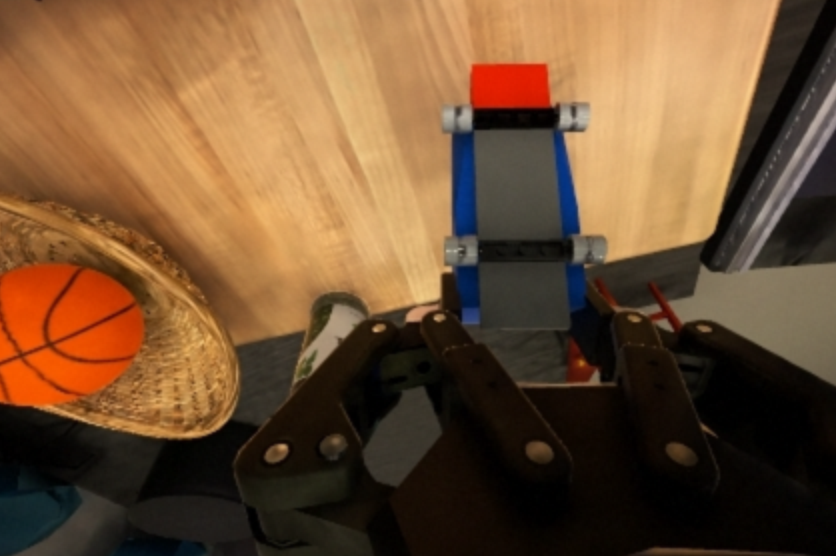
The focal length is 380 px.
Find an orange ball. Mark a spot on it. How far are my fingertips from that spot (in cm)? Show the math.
Where the fingertips would meet: at (509, 290), depth ≈ 16.6 cm
Orange ball: at (21, 349), depth ≈ 20.4 cm
Ahead = object depth - fingertip depth = 20.4 - 16.6 = 3.8 cm
Right of the fingertips ≈ -25.7 cm
Down from the fingertips ≈ 3.3 cm
Straight-line distance = √(ahead² + right² + down²) = √(3.8² + (-25.7)² + 3.3²) = 26.2 cm
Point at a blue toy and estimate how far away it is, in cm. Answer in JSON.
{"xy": [523, 205], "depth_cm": 14.4}
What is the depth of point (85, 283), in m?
0.232
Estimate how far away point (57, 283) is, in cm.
22.2
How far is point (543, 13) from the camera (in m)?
0.187
